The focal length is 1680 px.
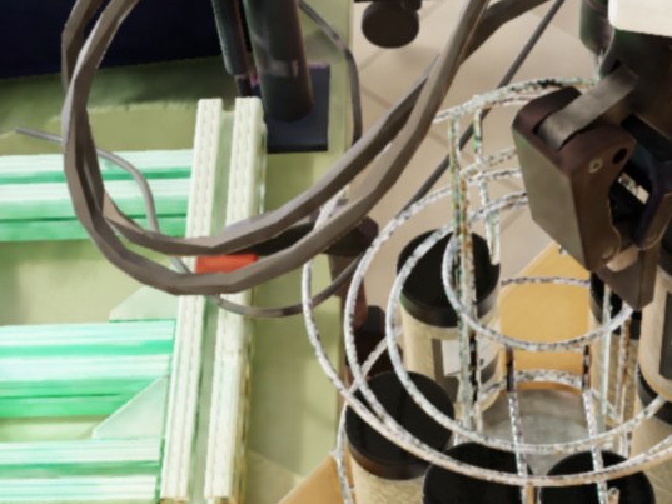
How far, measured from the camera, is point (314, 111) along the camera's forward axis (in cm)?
104.6

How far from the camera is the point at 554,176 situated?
1.548 feet

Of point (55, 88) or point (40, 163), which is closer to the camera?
point (40, 163)

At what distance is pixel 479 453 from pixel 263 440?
0.275 m

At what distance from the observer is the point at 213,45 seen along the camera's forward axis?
3.542ft

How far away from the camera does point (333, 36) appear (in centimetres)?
108.2

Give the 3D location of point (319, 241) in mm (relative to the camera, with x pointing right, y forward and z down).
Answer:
(-4, 387, -2)

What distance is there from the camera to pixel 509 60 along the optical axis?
83.99 inches

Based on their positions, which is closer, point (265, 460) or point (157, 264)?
point (157, 264)

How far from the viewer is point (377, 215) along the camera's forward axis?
2.002 metres

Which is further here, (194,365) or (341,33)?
(341,33)

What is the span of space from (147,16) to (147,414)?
28.8 centimetres

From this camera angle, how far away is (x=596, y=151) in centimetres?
46.1

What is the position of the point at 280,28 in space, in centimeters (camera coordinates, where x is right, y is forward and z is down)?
(-3.2, 97.7, -13.0)

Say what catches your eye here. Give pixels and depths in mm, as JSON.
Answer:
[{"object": "metal spice rack", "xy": [546, 412], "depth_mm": 778}]

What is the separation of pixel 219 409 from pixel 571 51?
1344 mm

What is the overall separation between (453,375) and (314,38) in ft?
1.333

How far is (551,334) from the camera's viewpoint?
815mm
